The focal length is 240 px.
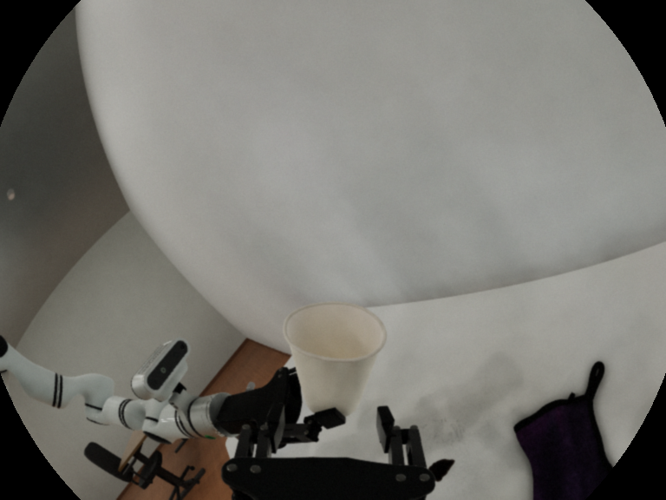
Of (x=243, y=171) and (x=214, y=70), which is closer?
(x=214, y=70)

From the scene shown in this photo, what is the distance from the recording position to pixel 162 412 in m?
0.233

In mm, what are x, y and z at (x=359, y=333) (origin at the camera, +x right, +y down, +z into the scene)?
(22, 70, 195)

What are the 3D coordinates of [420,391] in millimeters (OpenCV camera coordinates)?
(140, 227, 331)

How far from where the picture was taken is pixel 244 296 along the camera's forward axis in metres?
1.636

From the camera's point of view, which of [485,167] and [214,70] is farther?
[214,70]

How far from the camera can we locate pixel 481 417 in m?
0.220

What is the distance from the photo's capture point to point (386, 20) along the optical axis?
20.2 centimetres

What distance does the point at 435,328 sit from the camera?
42.1 centimetres

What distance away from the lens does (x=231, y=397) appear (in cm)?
23.0

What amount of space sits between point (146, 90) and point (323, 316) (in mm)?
1016

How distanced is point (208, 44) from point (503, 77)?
0.543m

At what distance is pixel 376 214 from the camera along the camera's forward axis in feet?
1.477

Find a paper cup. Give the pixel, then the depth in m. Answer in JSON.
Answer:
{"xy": [322, 336], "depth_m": 0.203}

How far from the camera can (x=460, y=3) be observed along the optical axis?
143 mm

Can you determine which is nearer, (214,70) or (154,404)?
(154,404)

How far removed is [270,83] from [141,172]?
5.014ft

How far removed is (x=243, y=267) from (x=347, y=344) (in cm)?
106.4
